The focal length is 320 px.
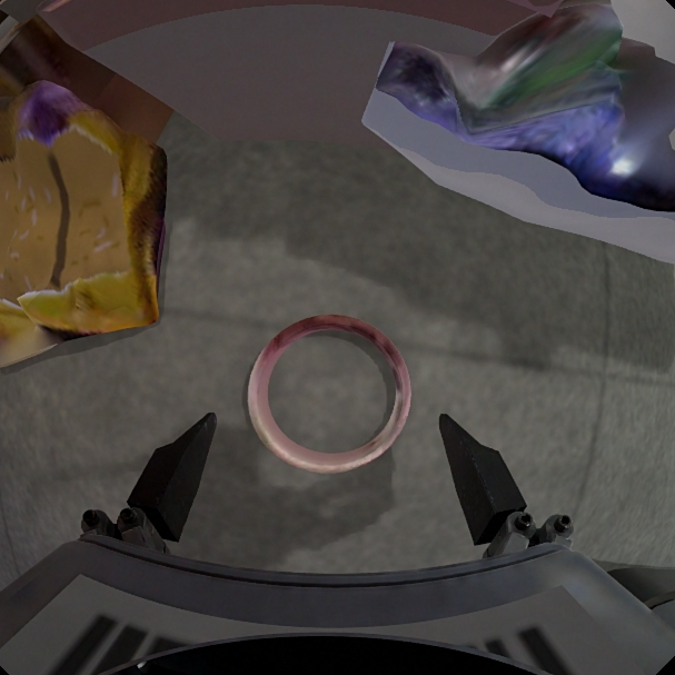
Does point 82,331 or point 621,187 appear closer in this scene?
point 621,187

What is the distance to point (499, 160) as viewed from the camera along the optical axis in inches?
3.31

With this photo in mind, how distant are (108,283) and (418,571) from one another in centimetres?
17.7

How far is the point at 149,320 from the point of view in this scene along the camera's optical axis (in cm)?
17.2

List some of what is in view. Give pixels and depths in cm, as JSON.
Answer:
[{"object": "yellow bag", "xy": [98, 225], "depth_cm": 13.4}, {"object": "tape roll", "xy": [261, 367], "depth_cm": 14.8}]

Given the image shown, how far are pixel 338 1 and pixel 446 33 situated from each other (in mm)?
36

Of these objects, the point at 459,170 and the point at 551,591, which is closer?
the point at 551,591

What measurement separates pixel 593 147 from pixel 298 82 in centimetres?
12.0

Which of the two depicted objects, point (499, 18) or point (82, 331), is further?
point (82, 331)

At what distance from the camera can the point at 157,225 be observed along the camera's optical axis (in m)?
0.146

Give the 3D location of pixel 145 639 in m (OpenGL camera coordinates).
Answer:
(-0.009, -0.014, -0.008)

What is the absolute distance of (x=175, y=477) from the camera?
92 mm

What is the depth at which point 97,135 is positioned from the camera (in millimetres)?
97

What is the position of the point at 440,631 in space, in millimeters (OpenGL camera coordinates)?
(5, -14, -11)

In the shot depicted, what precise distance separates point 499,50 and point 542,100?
0.023 metres

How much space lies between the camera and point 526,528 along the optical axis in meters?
0.069

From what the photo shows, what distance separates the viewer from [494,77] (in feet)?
0.263

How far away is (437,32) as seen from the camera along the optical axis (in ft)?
0.227
